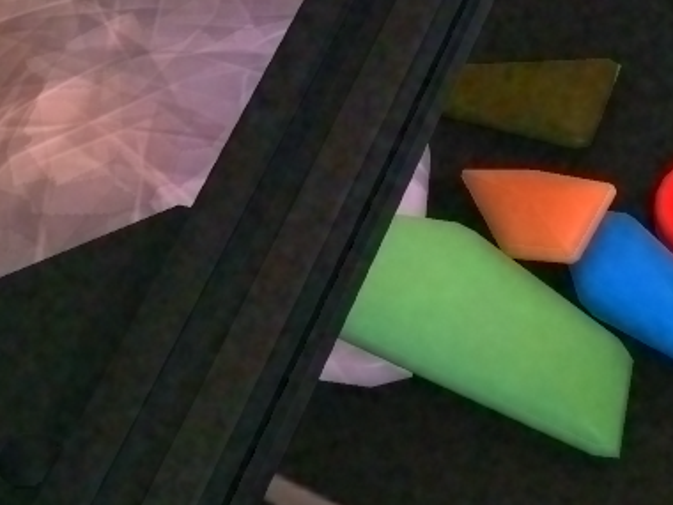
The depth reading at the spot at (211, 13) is 17.8 in.
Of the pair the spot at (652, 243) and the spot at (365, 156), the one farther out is the spot at (652, 243).
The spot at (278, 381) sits 9.5 in from the camera.
